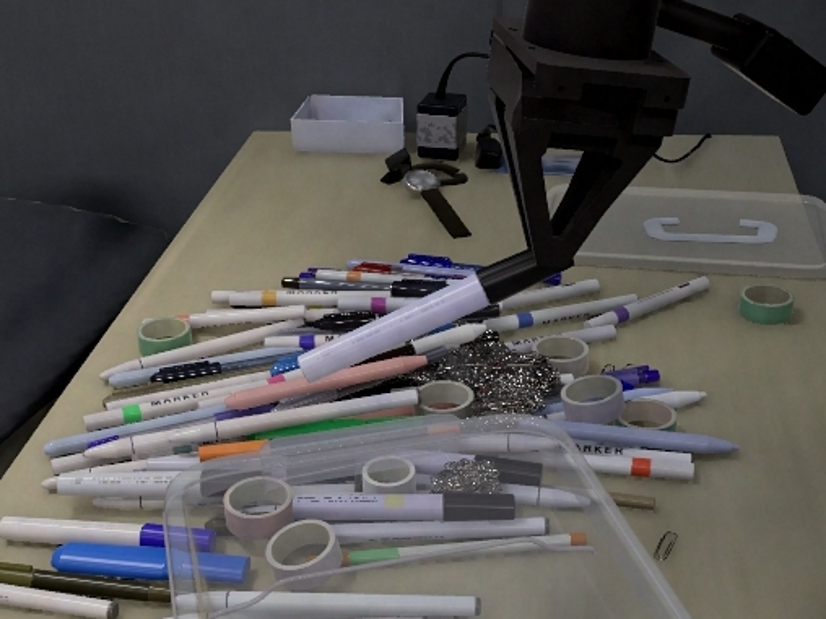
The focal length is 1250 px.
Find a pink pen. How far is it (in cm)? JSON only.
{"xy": [239, 398], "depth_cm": 88.7}
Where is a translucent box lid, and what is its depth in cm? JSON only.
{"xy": [617, 239], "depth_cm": 117.1}
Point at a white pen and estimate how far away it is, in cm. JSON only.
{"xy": [34, 600], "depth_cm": 72.4}
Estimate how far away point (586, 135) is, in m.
0.544
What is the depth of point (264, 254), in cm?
117.7
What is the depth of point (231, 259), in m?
1.169
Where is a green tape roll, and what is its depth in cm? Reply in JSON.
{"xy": [758, 303], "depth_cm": 105.1}
